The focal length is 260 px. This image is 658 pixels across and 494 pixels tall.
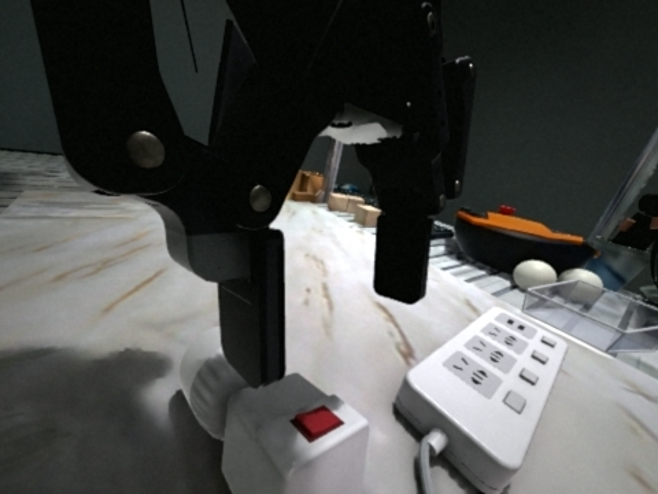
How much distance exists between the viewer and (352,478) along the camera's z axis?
0.324 ft

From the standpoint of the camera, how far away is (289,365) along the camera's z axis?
0.21 metres

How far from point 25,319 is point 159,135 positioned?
275mm

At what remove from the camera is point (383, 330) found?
282 mm

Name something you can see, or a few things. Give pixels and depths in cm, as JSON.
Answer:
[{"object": "white power strip", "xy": [513, 368], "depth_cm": 22.4}, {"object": "power strip cable", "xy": [424, 467], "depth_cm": 15.3}, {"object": "open-top rectangular container", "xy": [586, 310], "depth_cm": 42.2}]

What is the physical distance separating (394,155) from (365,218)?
0.57 m

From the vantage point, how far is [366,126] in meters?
0.08

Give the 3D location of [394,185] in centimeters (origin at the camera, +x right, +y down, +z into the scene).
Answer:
(2.6, -2.6, 11.0)

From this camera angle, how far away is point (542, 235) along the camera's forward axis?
48.7cm

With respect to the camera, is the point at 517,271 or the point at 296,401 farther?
the point at 517,271

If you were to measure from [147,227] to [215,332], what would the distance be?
0.33 meters

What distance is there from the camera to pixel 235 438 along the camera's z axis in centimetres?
10.2

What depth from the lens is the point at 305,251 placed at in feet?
1.42

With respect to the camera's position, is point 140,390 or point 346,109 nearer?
point 346,109

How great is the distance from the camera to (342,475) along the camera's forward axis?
9.4 centimetres

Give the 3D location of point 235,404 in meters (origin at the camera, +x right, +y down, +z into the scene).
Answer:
(-0.040, 0.066, 0.106)

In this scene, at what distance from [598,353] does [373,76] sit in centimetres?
44.9

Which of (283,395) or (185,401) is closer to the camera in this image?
(283,395)
